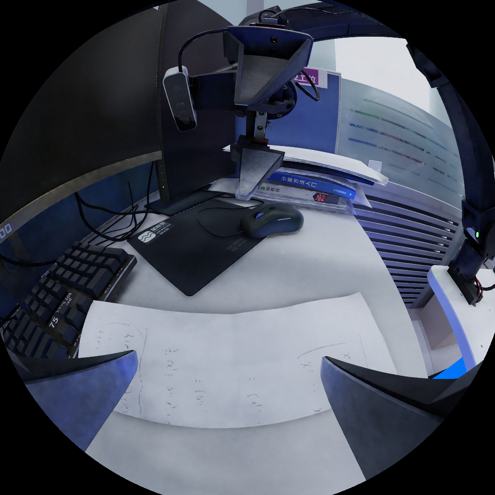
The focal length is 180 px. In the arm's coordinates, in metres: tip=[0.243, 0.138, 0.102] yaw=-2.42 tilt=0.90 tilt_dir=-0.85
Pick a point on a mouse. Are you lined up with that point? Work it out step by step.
Mouse: pixel (255, 222)
Spot straight below the gripper: (232, 394)
Gap right in the image ≈ 0.023 m
Gap up in the image ≈ 0.232 m
Image right, in the arm's axes = (cos(yaw), sin(yaw)) = (cos(-2.42), sin(-2.42)) = (-0.751, -0.661)
Image up, in the arm's axes = (-sin(yaw), cos(yaw)) = (0.661, -0.751)
Move = gap right · image right + gap up · image up = 0.023 · (-0.751, -0.661) + 0.232 · (0.661, -0.751) = (0.136, -0.189) m
Target = tip + move = (0.243, 0.138) + (0.136, -0.189) = (0.379, -0.051) m
Length of the move = √(0.136² + (-0.189)²) = 0.233 m
Lined up (within 0.02 m)? 0.233 ≥ 0.02, so no
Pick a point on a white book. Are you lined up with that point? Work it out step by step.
White book: pixel (267, 188)
Spot straight below the gripper: (232, 394)
Gap right in the image ≈ 0.055 m
Gap up in the image ≈ 0.387 m
Image right, in the arm's axes = (cos(yaw), sin(yaw)) = (cos(-2.42), sin(-2.42)) = (-0.751, -0.661)
Image up, in the arm's axes = (-sin(yaw), cos(yaw)) = (0.661, -0.751)
Move = gap right · image right + gap up · image up = 0.055 · (-0.751, -0.661) + 0.387 · (0.661, -0.751) = (0.215, -0.327) m
Target = tip + move = (0.243, 0.138) + (0.215, -0.327) = (0.458, -0.189) m
Length of the move = √(0.215² + (-0.327)²) = 0.391 m
Lined up (within 0.02 m)? 0.391 ≥ 0.02, so no
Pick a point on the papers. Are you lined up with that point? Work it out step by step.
Papers: pixel (309, 158)
Spot straight below the gripper: (232, 394)
Gap right in the image ≈ 0.154 m
Gap up in the image ≈ 0.404 m
Image right, in the arm's axes = (cos(yaw), sin(yaw)) = (cos(-2.42), sin(-2.42)) = (-0.751, -0.661)
Image up, in the arm's axes = (-sin(yaw), cos(yaw)) = (0.661, -0.751)
Move = gap right · image right + gap up · image up = 0.154 · (-0.751, -0.661) + 0.404 · (0.661, -0.751) = (0.151, -0.405) m
Target = tip + move = (0.243, 0.138) + (0.151, -0.405) = (0.394, -0.267) m
Length of the move = √(0.151² + (-0.405)²) = 0.432 m
Lined up (within 0.02 m)? 0.432 ≥ 0.02, so no
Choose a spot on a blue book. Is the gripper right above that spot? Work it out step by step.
Blue book: pixel (290, 179)
Spot straight below the gripper: (232, 394)
Gap right in the image ≈ 0.106 m
Gap up in the image ≈ 0.374 m
Image right, in the arm's axes = (cos(yaw), sin(yaw)) = (cos(-2.42), sin(-2.42)) = (-0.751, -0.661)
Image up, in the arm's axes = (-sin(yaw), cos(yaw)) = (0.661, -0.751)
Move = gap right · image right + gap up · image up = 0.106 · (-0.751, -0.661) + 0.374 · (0.661, -0.751) = (0.168, -0.351) m
Target = tip + move = (0.243, 0.138) + (0.168, -0.351) = (0.411, -0.213) m
Length of the move = √(0.168² + (-0.351)²) = 0.389 m
Lined up (within 0.02 m)? 0.389 ≥ 0.02, so no
